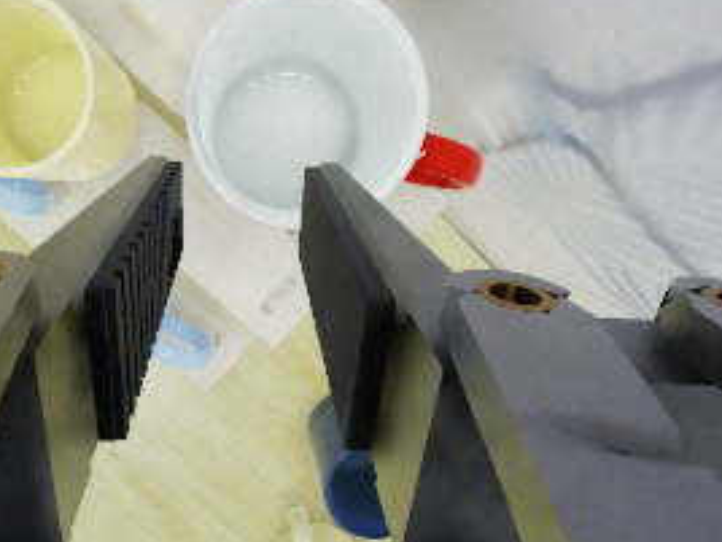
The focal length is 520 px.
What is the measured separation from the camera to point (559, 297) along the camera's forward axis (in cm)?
4.7

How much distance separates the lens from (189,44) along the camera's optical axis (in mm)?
244

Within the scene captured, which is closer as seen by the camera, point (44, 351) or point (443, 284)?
point (44, 351)

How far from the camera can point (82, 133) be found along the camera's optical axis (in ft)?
0.662

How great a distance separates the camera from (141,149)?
0.971 feet

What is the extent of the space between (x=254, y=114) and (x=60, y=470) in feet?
0.753

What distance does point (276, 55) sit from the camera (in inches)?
9.36

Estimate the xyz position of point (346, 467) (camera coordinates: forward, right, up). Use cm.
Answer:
(47.0, -2.1, -17.5)

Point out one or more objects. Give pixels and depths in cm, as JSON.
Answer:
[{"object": "red mug", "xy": [338, 90], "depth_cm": 25.6}]

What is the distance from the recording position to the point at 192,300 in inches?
14.67

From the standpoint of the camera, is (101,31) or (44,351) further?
(101,31)

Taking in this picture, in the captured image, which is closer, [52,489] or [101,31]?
[52,489]

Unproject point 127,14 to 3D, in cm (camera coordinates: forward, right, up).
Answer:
(23.4, -11.5, 12.5)

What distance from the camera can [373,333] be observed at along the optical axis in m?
0.056

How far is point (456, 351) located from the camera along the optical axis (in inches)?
1.66

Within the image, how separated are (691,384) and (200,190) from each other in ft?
0.976

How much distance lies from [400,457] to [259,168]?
22.1 centimetres

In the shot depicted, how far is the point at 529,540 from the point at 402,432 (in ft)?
0.081
